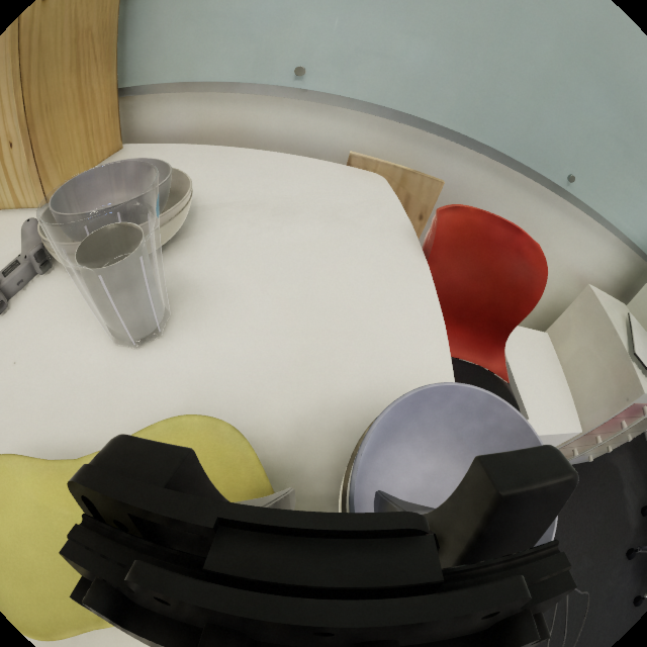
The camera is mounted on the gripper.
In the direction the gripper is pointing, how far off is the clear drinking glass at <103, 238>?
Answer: Roughly 1.5 inches.
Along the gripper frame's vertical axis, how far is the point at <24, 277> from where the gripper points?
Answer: Up by 4.4 inches.
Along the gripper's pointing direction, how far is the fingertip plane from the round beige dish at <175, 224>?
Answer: Roughly 8.4 inches.
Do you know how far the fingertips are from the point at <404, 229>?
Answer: Roughly 16.9 inches.
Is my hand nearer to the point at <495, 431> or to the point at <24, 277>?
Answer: The point at <495, 431>.
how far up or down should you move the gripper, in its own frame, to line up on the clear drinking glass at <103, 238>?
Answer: Up by 5.3 inches.
